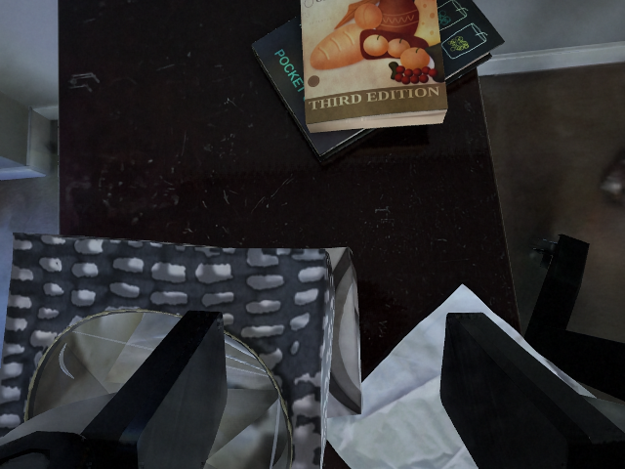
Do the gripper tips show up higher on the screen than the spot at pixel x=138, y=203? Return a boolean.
false

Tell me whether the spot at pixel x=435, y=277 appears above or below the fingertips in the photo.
above

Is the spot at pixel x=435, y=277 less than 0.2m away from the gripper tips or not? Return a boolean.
false

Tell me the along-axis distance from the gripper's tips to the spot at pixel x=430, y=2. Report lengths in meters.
0.303m

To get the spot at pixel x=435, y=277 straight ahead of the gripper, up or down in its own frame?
down

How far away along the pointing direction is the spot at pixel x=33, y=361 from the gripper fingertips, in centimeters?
3.5cm

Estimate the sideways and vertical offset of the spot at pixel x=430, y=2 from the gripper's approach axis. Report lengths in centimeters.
10.8cm right and 19.2cm up

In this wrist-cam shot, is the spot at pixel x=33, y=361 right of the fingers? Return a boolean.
false

